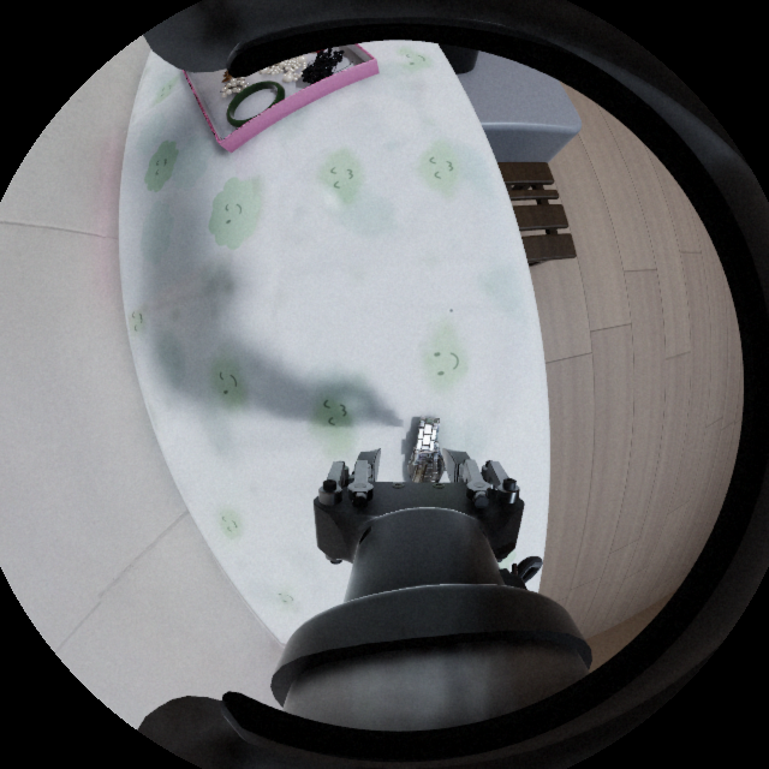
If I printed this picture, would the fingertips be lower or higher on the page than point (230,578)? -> higher
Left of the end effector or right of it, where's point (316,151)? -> left
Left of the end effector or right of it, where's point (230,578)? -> left
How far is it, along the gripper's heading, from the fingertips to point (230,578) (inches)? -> approximately 3.7 inches
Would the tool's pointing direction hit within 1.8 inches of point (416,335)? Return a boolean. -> false
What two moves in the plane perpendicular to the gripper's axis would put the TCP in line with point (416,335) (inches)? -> 0.2 inches right, then 3.8 inches up
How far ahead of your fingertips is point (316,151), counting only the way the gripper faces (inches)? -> approximately 0.5 inches
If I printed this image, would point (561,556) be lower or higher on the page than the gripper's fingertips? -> lower
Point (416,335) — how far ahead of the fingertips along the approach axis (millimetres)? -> approximately 39 millimetres
